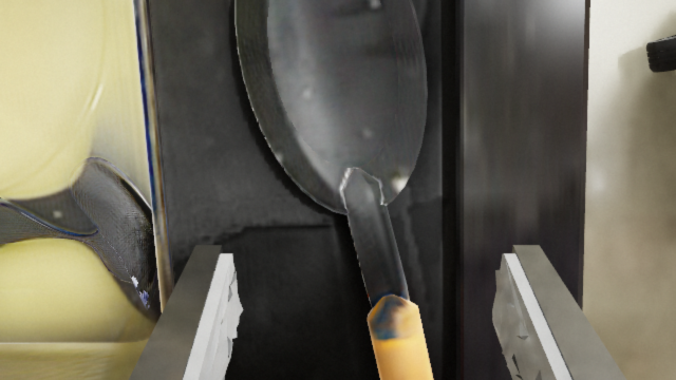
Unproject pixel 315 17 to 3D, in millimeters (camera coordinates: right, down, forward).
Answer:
(-7, -49, 174)

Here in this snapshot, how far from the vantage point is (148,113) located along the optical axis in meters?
0.209

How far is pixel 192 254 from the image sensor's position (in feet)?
0.330

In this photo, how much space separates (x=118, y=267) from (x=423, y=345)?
0.243 m

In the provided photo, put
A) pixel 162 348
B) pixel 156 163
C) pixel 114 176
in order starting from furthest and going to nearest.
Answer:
pixel 114 176 > pixel 156 163 > pixel 162 348

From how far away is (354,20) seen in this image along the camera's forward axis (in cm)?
17.3

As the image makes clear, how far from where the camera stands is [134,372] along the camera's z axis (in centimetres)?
7.8

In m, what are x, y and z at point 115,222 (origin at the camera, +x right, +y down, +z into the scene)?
(-0.130, 0.019, 0.356)

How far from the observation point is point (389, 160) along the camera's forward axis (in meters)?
0.173

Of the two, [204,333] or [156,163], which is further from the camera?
[156,163]

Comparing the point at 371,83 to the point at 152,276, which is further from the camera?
the point at 152,276

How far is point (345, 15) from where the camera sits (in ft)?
0.568

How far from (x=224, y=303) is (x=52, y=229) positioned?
1.004 feet

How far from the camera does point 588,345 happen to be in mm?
82

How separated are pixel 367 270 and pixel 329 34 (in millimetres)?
69

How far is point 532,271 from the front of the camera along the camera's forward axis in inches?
3.80

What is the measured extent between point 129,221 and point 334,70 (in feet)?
0.730
